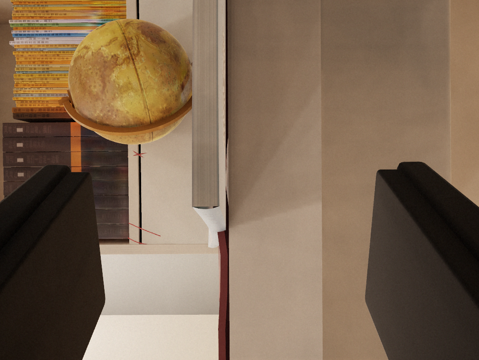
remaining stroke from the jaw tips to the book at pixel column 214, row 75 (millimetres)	29
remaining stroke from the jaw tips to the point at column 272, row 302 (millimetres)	62
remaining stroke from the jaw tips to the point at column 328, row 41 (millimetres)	143
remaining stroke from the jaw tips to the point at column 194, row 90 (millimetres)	28
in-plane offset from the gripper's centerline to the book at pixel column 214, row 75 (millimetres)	left 4 / up 19
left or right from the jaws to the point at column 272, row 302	right
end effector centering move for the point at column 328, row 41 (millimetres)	right 37 / up 13
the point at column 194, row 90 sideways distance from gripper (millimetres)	left 8
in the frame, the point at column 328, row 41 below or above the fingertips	above
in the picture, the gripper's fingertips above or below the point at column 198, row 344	above
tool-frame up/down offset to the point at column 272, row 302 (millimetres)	down 54
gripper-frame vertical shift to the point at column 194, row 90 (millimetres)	up 17
